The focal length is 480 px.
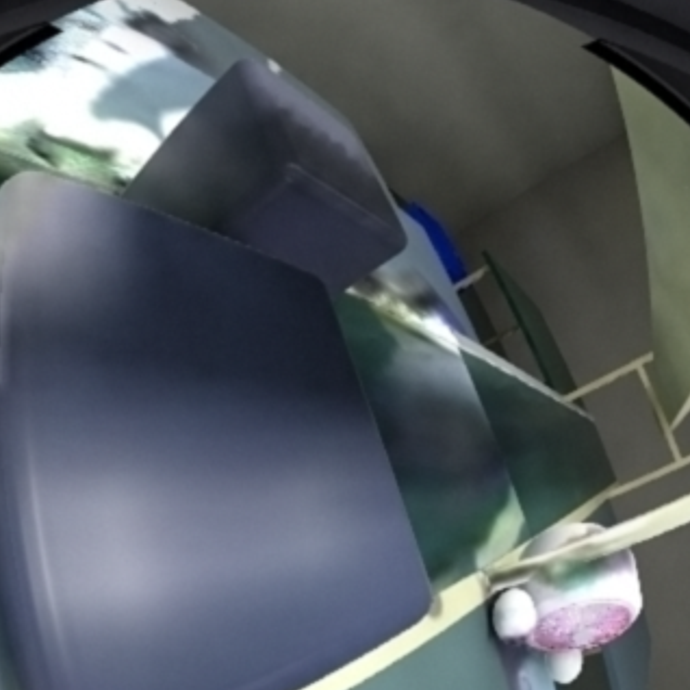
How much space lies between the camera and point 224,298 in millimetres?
154

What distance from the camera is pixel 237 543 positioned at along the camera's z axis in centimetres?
10.7

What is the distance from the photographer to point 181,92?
653 mm

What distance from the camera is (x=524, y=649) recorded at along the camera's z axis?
602 millimetres

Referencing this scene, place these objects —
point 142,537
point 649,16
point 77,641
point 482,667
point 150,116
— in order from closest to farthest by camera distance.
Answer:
point 649,16 < point 77,641 < point 142,537 < point 482,667 < point 150,116

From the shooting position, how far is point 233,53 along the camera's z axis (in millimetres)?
1101

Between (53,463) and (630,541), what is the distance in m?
0.642

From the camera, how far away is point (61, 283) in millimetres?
105

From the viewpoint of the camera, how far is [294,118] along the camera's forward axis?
0.324 m

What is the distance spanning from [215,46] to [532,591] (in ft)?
4.300

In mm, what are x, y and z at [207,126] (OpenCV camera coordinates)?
(-102, -171, 338)

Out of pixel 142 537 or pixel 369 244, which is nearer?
pixel 142 537

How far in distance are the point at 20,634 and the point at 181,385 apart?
0.073 meters

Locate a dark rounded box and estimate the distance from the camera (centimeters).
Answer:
(144,469), 9.8 centimeters

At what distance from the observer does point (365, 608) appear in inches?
5.03

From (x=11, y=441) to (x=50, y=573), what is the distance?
0.090 ft

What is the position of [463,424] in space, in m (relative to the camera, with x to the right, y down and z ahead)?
(0.211, 0.137, 0.834)

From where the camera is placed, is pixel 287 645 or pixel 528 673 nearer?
pixel 287 645
